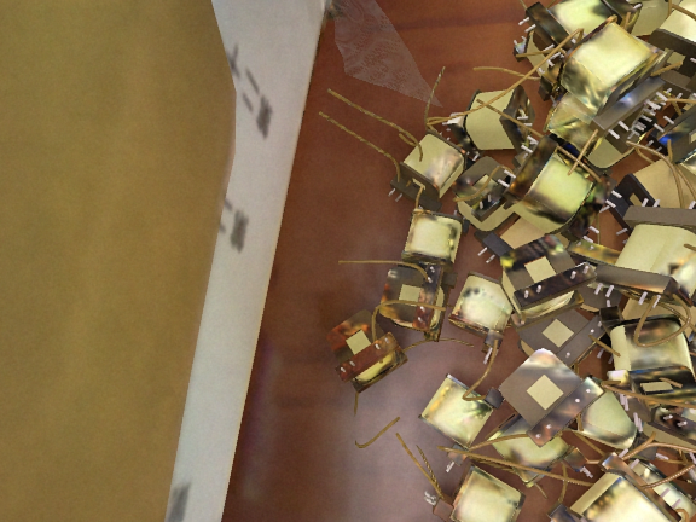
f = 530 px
What's the camera depth reading for the heaped yellow coil near column 656, row 361?
a. 23cm
b. 11cm
c. 47cm
d. 5cm
b. 11cm
How far away from the viewer does point column 114, row 91 sit?
a. 4cm
b. 8cm
b. 8cm
the camera and point column 470, row 505 more than 20cm apart?
a. Yes
b. No
b. No
Of point column 42, row 131 and point column 598, row 162, which sits deeper in the scene?
a. point column 42, row 131
b. point column 598, row 162
b. point column 598, row 162
Distance of point column 163, row 328 from camera < 4cm?
a. Yes
b. No
b. No
What's nearer the camera in this picture, point column 144, row 52 or point column 645, row 389?
a. point column 144, row 52
b. point column 645, row 389
a. point column 144, row 52
Not the pixel distance, the real one: how far is point column 163, row 328 from the heaped yellow coil near column 656, row 361?
a. 10cm
b. 6cm
c. 4cm
d. 17cm
a. 10cm
